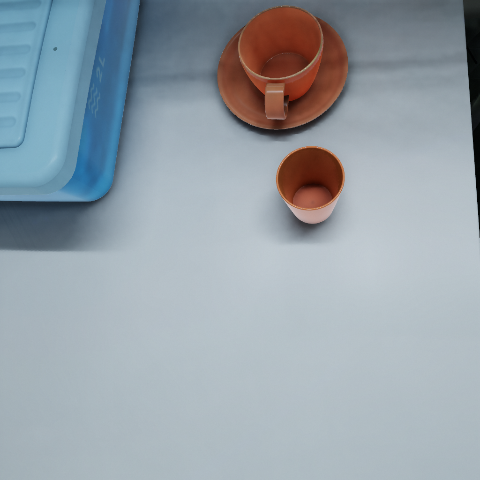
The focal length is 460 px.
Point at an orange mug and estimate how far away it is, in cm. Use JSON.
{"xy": [276, 63], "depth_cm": 35.2}
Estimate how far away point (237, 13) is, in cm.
37.6
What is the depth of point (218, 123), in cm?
35.7
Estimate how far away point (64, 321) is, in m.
0.344
